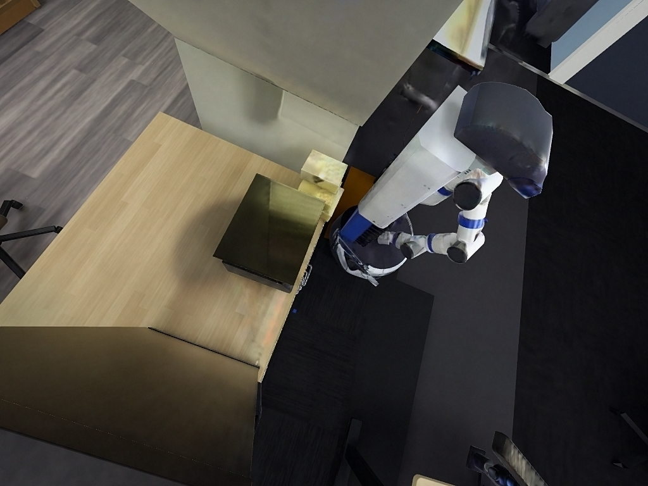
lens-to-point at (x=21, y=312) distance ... 81.2 cm
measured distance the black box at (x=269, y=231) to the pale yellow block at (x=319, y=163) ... 35.8 cm
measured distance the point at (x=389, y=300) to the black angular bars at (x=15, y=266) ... 233.1 cm
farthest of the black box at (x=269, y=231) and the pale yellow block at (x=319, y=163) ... the pale yellow block
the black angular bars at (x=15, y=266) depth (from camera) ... 145.6 cm
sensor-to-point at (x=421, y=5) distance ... 22.5 cm
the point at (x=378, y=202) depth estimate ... 109.8 cm
